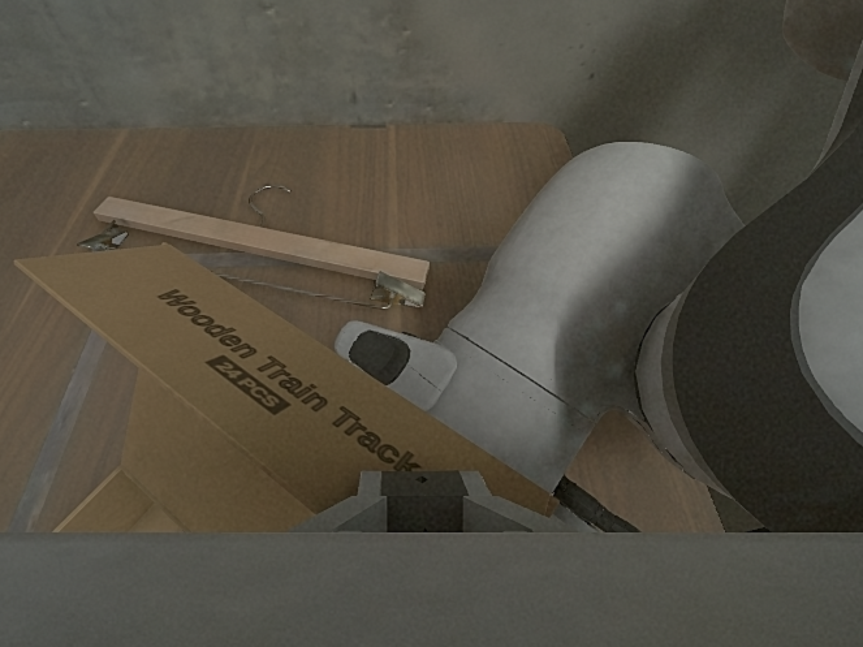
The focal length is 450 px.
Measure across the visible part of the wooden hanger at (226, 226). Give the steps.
Actual size ≈ 35.2 cm
Endpoints: (104, 201), (429, 268)
Apparent size = √((429 − 104)² + (268 − 201)²) = 332 px
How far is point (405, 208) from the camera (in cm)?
49.3
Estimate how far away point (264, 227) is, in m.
0.48
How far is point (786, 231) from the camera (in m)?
0.12
